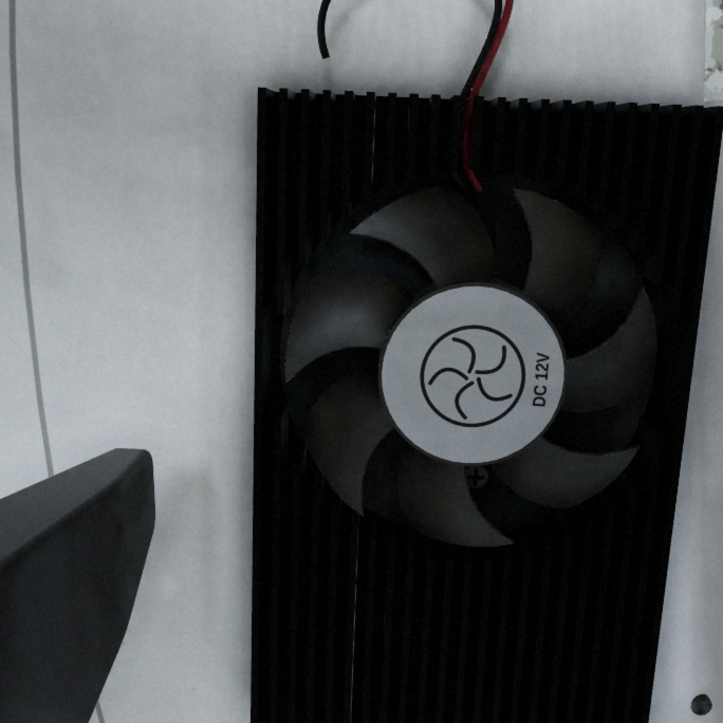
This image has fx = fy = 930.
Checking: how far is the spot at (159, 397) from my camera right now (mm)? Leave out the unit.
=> 133
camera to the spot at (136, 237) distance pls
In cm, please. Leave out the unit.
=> 12.8
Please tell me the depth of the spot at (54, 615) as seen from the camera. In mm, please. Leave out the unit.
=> 84
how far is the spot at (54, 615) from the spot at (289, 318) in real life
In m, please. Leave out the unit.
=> 0.054
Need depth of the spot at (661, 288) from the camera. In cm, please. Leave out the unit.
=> 12.0
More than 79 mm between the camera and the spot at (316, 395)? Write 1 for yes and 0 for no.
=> 1
